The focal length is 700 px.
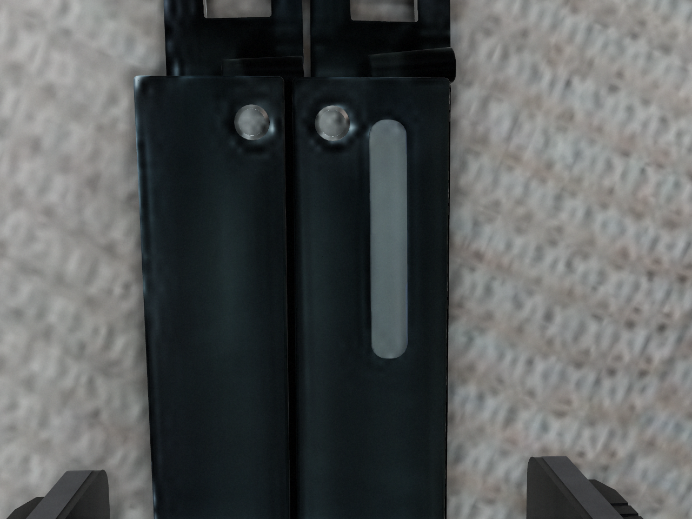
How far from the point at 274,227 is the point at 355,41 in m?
0.042

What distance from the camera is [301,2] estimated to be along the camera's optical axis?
0.469 ft

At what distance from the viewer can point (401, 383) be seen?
145mm

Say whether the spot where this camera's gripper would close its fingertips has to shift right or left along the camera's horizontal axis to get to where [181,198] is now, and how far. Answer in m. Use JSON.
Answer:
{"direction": "left", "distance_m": 0.027}

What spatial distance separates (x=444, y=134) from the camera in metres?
0.140

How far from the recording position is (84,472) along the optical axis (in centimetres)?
13.4

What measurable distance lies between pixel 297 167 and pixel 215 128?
0.018 meters

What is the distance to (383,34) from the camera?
0.473 feet

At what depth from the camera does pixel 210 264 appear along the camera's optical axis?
0.140m

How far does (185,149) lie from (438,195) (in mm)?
51

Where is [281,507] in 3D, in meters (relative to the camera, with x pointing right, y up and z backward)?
(-0.014, -0.052, -0.147)

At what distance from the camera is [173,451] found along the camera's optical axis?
14.5cm

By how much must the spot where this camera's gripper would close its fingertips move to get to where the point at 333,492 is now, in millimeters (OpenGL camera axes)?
(3, 1, 1)

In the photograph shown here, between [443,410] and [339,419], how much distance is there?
0.022m

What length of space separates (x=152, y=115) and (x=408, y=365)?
0.072 meters

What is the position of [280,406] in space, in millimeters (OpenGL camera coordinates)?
(-14, -30, -145)

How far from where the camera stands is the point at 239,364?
0.143 metres

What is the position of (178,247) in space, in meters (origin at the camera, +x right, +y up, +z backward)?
(-0.034, 0.002, -0.140)

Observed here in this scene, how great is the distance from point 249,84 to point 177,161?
0.82 inches

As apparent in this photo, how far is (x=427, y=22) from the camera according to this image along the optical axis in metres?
0.144

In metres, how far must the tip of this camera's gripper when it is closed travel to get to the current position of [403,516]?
0.018
